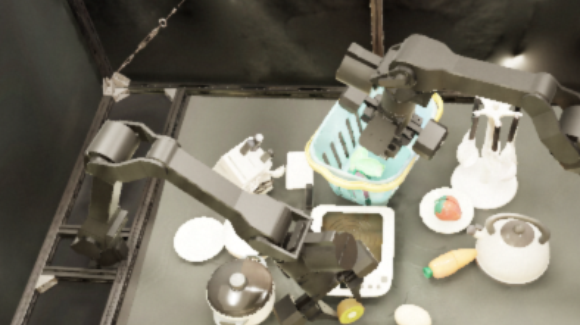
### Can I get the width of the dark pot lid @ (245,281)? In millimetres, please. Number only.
113

